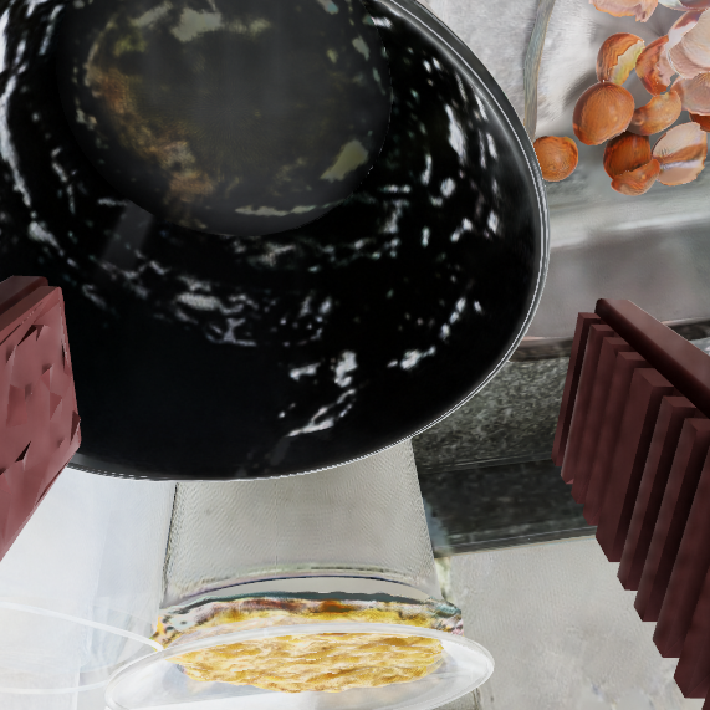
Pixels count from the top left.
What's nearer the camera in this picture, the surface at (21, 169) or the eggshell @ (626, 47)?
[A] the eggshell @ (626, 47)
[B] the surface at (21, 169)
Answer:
B
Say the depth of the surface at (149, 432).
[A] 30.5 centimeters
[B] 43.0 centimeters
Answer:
A
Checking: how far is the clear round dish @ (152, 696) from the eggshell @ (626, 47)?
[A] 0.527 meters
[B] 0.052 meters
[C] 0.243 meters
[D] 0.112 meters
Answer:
A
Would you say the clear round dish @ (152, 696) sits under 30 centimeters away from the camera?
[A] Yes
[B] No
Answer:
B
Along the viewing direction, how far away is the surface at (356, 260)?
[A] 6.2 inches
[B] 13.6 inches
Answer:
B
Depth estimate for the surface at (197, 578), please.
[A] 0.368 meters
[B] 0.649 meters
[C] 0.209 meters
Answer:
A
